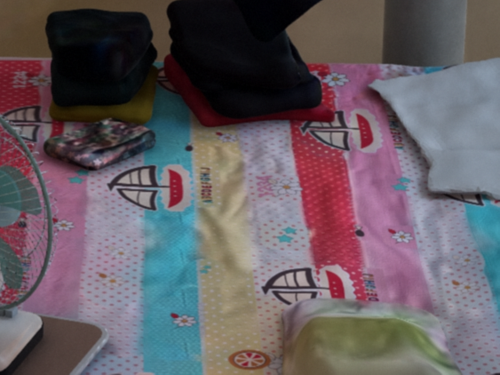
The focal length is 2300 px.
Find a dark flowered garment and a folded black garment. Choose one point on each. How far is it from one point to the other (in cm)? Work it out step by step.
Dark flowered garment: at (85, 148), depth ≈ 427.5 cm
Folded black garment: at (83, 36), depth ≈ 444.5 cm
Offset in the image plane ≈ 21.8 cm
Depth offset = 444.5 - 427.5 = 17.0 cm
Total distance = sqrt(offset in the image plane^2 + depth offset^2) = sqrt(21.8^2 + 17.0^2) = 27.6 cm
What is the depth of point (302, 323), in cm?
367.3
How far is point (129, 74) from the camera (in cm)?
445.0
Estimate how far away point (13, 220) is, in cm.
339.6
